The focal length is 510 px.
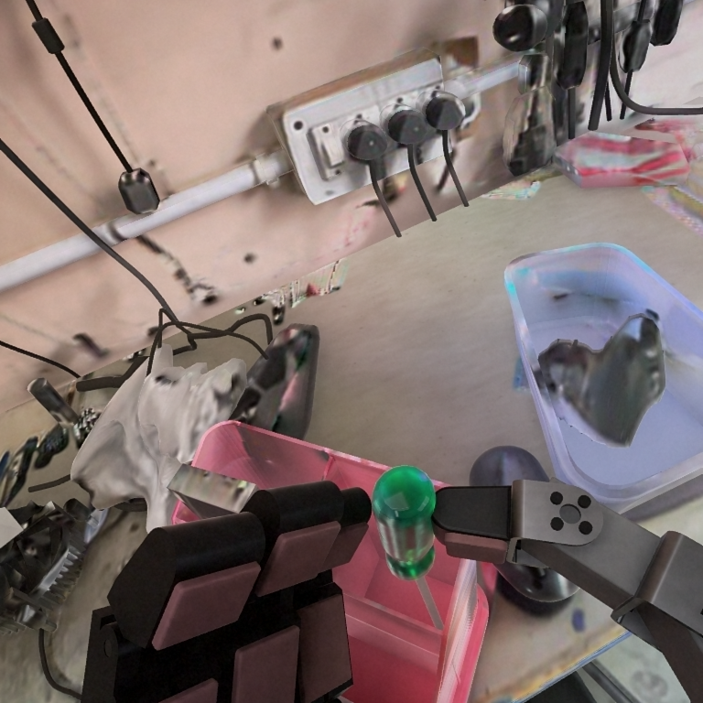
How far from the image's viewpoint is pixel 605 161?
1.857 feet

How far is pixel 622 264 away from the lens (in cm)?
39.9

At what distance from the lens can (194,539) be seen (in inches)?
4.64

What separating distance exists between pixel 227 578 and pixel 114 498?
33.7 cm

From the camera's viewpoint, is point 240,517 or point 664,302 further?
point 664,302

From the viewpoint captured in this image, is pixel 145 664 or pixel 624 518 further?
pixel 624 518

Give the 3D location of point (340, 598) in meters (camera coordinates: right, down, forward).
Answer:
(-0.004, 0.093, 0.193)

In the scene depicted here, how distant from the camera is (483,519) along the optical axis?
17.1 centimetres

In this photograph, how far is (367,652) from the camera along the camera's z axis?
31.5 centimetres

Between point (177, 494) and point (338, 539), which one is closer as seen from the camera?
point (338, 539)

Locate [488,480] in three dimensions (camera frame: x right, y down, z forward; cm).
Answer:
(9.0, 8.5, 33.7)

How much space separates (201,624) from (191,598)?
0.041 ft

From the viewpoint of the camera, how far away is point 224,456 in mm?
296

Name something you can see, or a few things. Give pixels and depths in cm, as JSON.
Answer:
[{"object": "long dark grey rod", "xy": [617, 695], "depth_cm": 35.3}, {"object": "green screwdriver", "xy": [411, 528], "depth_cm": 17.1}]

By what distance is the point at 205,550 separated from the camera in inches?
4.66

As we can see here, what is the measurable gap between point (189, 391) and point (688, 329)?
37.2cm

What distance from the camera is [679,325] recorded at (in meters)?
0.359

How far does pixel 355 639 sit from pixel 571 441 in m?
0.204
